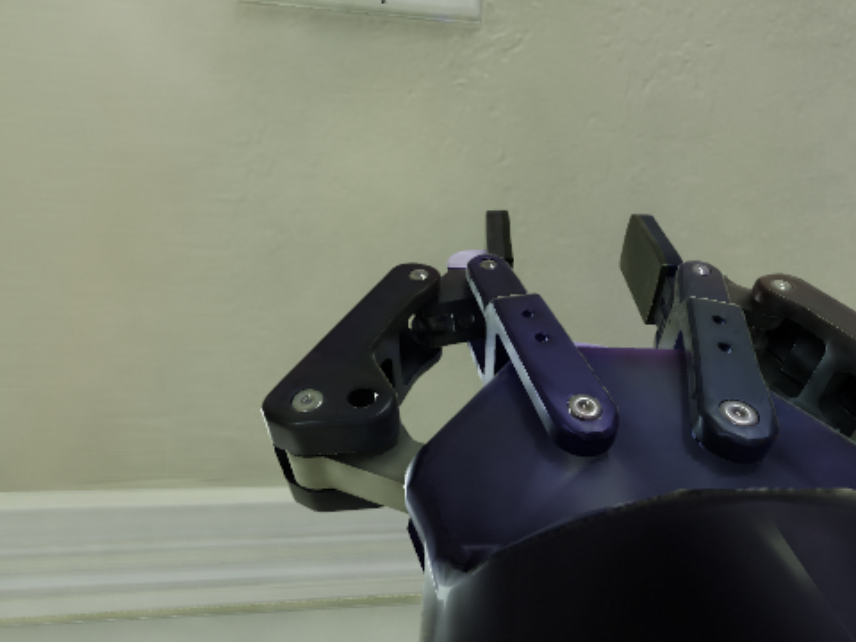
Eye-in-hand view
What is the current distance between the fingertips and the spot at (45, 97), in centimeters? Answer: 26.3
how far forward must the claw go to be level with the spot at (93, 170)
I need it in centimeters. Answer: 7.1
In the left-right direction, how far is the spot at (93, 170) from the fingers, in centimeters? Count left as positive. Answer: 22.7
